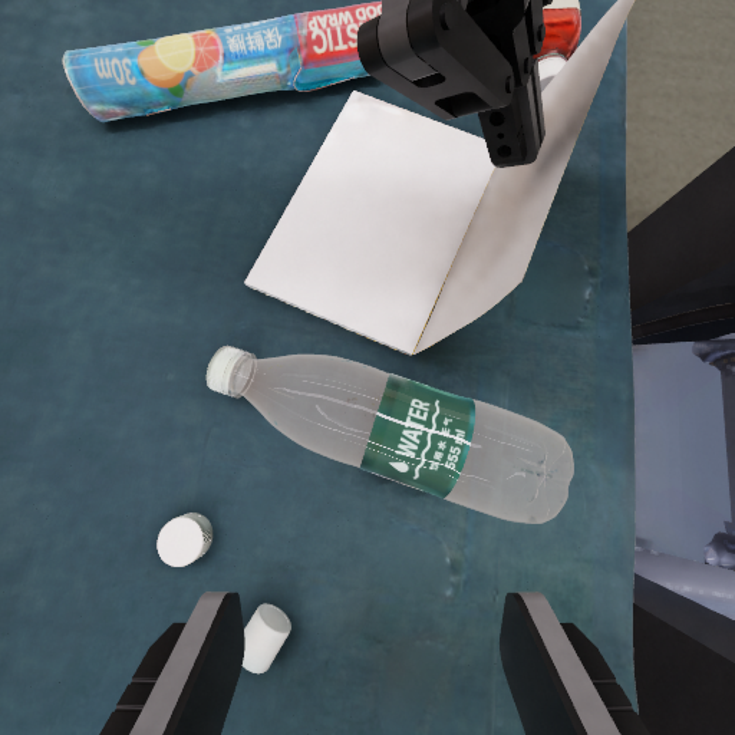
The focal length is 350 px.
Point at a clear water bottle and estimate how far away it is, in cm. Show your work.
Pixel: (371, 417)
Endpoints: (231, 373), (568, 485)
Span in the image = sqrt((568 - 231)**2 + (485 - 373)**2) = 355 px
Actual span ~ 21.0 cm
Depth = focal length * actual span / span in the image = 350 * 21.0 / 355 = 20.7 cm
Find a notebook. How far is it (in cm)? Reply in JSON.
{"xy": [385, 167], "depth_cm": 30.1}
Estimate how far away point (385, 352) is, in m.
0.27
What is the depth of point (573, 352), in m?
0.27
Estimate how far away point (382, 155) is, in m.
0.30
